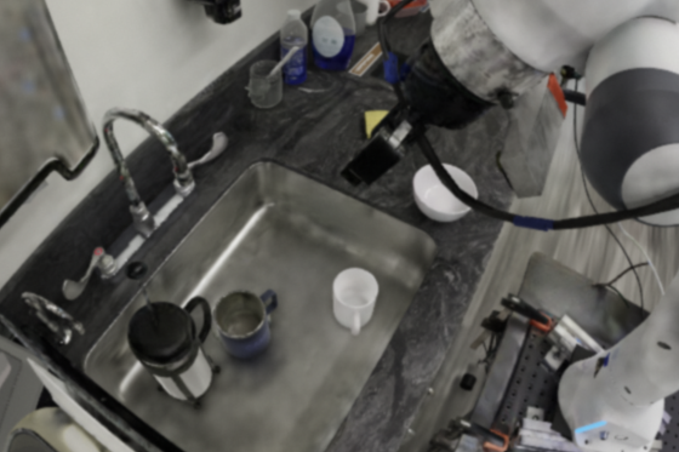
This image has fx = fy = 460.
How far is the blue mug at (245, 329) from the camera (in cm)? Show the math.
Real size ≈ 12.4 cm
Edges: (245, 290), (245, 358)
Apparent size = 358 − 290 = 68 px
Depth = focal length × real size / apparent size = 460 × 12.4 / 68 = 83.9 cm
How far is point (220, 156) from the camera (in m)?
0.884
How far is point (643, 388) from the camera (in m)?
0.484
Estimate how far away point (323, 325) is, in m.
0.855
